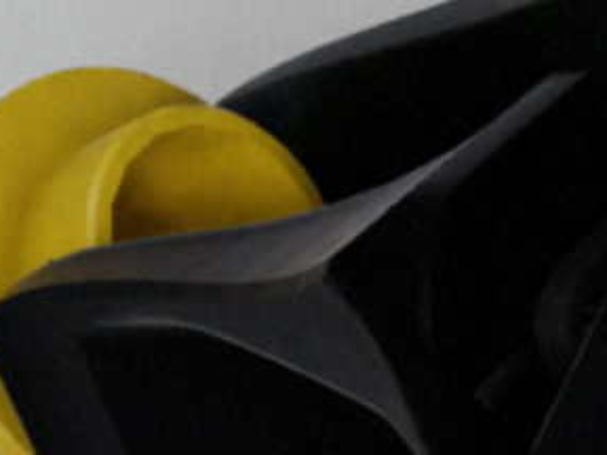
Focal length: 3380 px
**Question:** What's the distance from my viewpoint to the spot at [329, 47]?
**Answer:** roughly 0.301 m

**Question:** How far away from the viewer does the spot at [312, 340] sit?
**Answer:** roughly 0.238 m

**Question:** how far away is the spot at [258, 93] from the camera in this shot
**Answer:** roughly 0.301 m

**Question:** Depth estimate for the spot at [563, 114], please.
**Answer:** roughly 0.231 m

